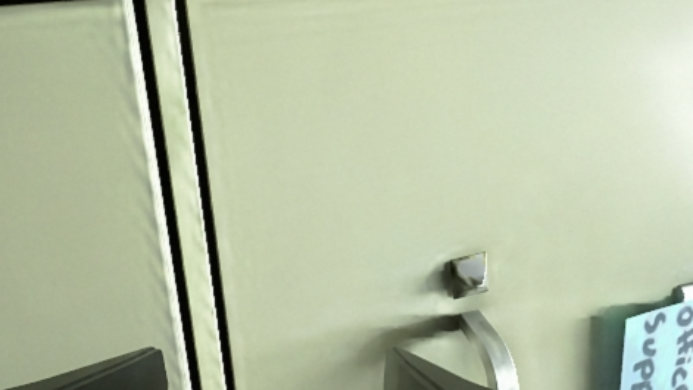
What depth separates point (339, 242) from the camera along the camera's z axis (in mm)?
214

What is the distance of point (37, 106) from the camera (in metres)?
0.164

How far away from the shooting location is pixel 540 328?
25.0cm

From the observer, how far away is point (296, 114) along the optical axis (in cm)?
19.4

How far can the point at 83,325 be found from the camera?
0.623ft

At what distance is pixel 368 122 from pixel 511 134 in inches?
2.13

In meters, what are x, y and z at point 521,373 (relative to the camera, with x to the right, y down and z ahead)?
(0.071, 0.071, 0.255)

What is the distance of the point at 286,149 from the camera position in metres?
0.197

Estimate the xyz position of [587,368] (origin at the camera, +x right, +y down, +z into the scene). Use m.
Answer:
(0.100, 0.071, 0.263)

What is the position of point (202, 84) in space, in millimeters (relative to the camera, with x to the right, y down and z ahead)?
(-46, -35, 183)

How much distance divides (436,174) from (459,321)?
6.2 centimetres

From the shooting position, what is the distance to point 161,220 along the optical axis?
0.185 meters

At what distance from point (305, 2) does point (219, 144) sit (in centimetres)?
5.3

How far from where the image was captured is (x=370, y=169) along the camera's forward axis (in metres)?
0.207

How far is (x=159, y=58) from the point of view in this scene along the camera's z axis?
17.8cm
